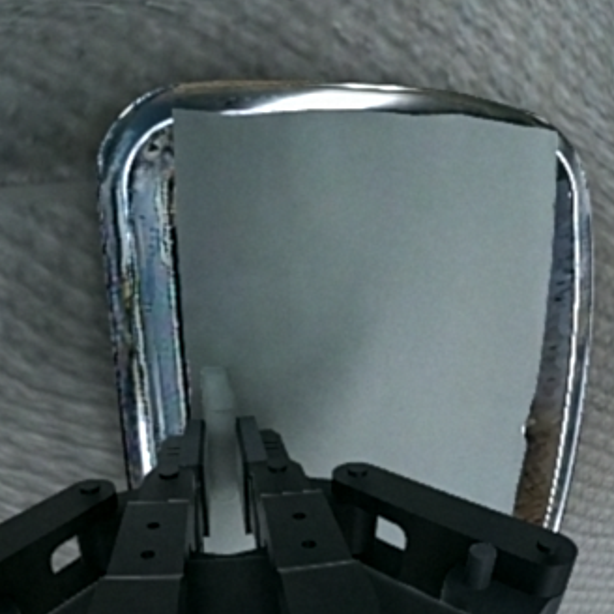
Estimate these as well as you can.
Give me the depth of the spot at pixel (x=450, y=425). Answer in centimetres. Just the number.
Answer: 19.1
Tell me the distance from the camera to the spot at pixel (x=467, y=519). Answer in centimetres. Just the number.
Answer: 8.8
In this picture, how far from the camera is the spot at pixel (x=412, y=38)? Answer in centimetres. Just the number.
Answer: 17.5
